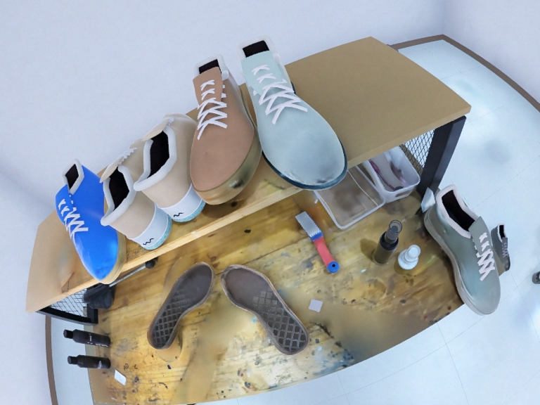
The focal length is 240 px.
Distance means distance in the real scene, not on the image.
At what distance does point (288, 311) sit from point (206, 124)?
38.2 centimetres

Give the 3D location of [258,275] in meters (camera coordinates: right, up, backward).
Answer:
(-0.026, -0.165, -0.533)

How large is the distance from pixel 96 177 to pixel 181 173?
280mm

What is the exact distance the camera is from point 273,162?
31.0 cm

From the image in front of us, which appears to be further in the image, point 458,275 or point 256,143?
point 458,275

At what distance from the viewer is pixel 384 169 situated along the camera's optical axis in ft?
1.88

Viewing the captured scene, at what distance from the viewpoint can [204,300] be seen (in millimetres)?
535

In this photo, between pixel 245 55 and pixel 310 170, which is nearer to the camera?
pixel 310 170

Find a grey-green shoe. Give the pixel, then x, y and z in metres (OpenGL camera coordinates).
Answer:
(454, 232), at (0.356, -0.058, -0.376)

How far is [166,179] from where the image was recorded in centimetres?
27.2

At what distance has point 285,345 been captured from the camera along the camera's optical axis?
0.43 meters

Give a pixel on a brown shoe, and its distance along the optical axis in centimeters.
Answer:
[215, 152], 28.1 centimeters

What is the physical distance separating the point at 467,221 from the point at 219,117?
0.50 meters

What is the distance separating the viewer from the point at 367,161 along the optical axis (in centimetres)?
52.4

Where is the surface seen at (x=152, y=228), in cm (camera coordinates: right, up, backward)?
(-16.1, -3.6, -30.6)

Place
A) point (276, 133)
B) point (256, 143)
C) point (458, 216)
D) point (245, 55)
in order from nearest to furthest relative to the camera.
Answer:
point (276, 133)
point (256, 143)
point (245, 55)
point (458, 216)

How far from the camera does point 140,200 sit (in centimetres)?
29.6

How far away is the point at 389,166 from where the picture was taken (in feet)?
1.88

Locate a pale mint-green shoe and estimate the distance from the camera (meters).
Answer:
[309, 138], 0.260 meters

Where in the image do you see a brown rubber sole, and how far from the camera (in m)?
(248, 283), 0.532 m

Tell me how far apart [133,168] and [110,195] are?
6.6 cm
